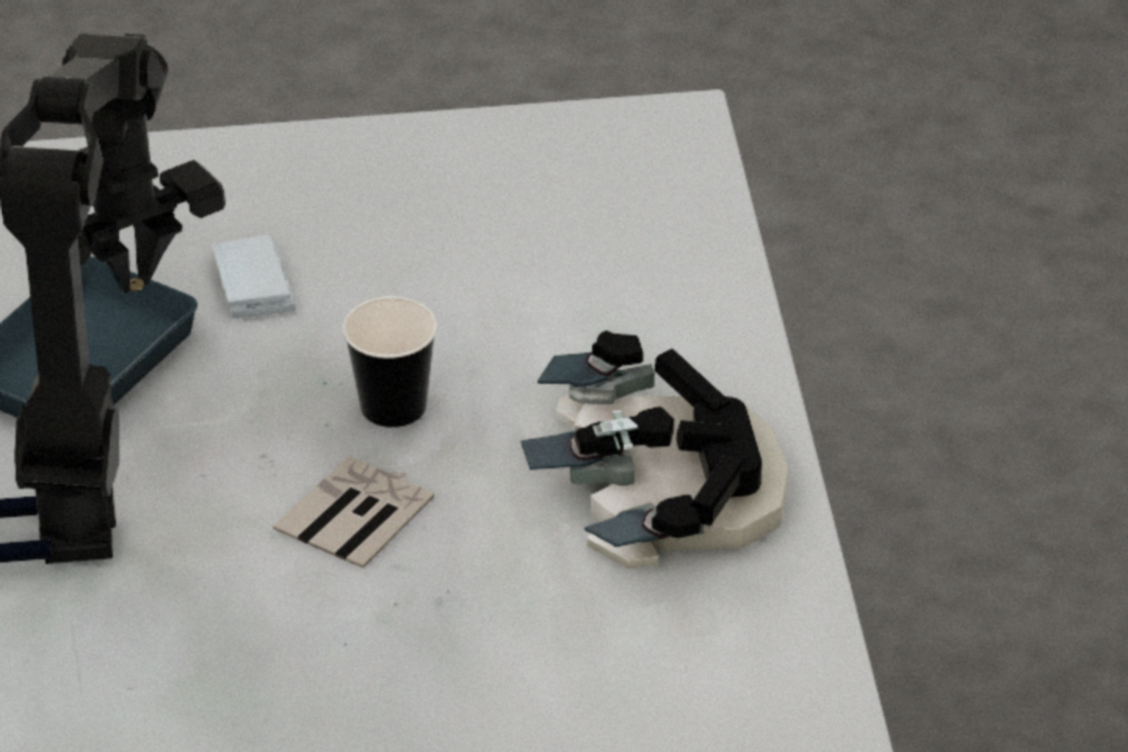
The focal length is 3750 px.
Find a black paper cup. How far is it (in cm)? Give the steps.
Pixel: (404, 362)
Endpoints: (390, 296), (390, 427)
Span in the image = 427 - 296 = 131 px
Real span: about 12.4 cm
Depth = focal length * real span / span in the image = 3750 * 12.4 / 131 = 355.0 cm
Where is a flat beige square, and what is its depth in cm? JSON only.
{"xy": [373, 502], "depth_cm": 345.3}
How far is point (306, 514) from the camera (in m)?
3.441
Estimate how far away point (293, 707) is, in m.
3.262
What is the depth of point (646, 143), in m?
3.870
